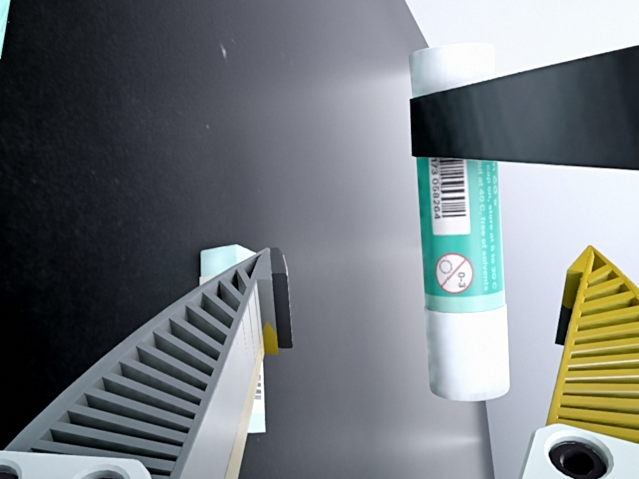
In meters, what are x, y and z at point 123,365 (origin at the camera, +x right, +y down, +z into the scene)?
(-0.024, 0.016, 0.086)

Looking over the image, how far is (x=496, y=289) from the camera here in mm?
160

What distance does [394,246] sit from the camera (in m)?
0.452

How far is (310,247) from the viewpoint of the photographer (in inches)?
12.60

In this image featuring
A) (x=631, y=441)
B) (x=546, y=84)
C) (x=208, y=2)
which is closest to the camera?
(x=631, y=441)

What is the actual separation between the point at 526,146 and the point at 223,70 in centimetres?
16.3

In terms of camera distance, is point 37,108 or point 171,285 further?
point 171,285

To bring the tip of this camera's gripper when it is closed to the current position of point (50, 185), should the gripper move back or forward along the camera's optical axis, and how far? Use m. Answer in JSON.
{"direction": "forward", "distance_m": 0.051}

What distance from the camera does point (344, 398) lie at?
32.8 centimetres

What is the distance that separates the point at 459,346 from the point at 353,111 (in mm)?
278

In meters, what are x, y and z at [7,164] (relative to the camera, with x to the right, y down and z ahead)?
(-0.072, -0.017, 0.160)

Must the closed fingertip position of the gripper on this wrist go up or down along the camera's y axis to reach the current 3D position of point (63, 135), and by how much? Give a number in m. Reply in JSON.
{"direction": "up", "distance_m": 0.031}

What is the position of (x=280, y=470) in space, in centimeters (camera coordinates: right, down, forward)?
(-1.4, 8.6, 25.8)

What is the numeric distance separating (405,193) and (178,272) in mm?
311

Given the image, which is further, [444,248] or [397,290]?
[397,290]

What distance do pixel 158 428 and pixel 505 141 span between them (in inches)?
3.52

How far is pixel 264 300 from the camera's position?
107mm

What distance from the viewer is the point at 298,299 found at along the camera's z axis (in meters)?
0.298

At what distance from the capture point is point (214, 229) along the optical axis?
0.242m

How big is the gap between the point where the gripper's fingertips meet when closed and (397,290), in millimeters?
326

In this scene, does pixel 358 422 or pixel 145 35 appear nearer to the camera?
pixel 145 35

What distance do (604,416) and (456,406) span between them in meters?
0.488

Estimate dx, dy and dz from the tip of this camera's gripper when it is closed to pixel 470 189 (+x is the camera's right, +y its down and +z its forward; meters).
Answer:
(0.023, -0.015, 0.035)

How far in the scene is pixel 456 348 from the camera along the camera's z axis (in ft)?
0.526

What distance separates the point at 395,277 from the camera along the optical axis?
44.3cm

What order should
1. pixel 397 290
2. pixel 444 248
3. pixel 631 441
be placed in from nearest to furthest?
pixel 631 441
pixel 444 248
pixel 397 290
